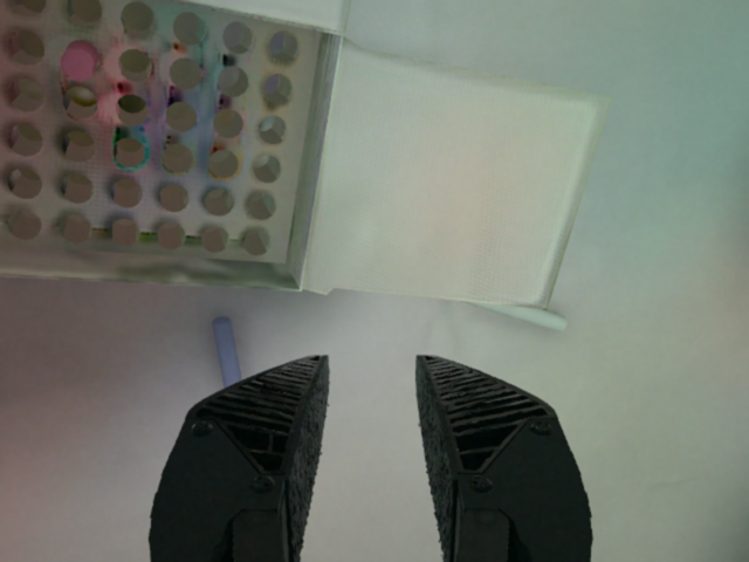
From the tips of the fingers, how far is it to the violet chalk stick at pixel (226, 338)?
Answer:
10.4 cm
What left-right shift would put the TCP in line with the spot at pixel (167, 59)?
Answer:
5.8 cm to the left
What's the sideways correction so the jaws line up with the spot at pixel (71, 213)?
Answer:
8.9 cm to the left
How much approach distance remains between the fingertips and the spot at pixel (71, 213)?
Answer:
1.6 cm
